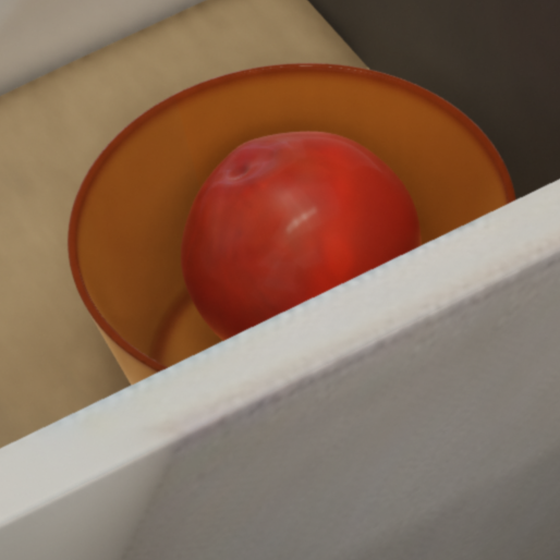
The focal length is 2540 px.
Q: Is the surface at 555,95 nearer than 34 inches to the camera or not?
a) Yes
b) No
A: a) Yes
Q: Is the surface at 453,151 nearer than 34 inches to the camera or not?
a) No
b) Yes
A: b) Yes
Q: Is the surface at 356,129 nearer than 40 inches to the camera or not?
a) Yes
b) No
A: a) Yes
Q: Is the surface at 129,277 nearer than 8 inches to the camera or not?
a) No
b) Yes
A: a) No
Q: Is the surface at 354,233 nearer than 8 inches to the camera or not?
a) Yes
b) No
A: b) No
Q: Is the surface at 533,52 nearer than 10 inches to the camera or not?
a) Yes
b) No
A: b) No
Q: Find the depth of the surface at 104,263.
a) 40 inches
b) 27 inches
c) 19 inches
A: c) 19 inches
Q: Could you tell me how far apart the surface at 555,95 and the surface at 104,263 really are?
a) 3 inches
b) 6 inches
A: a) 3 inches
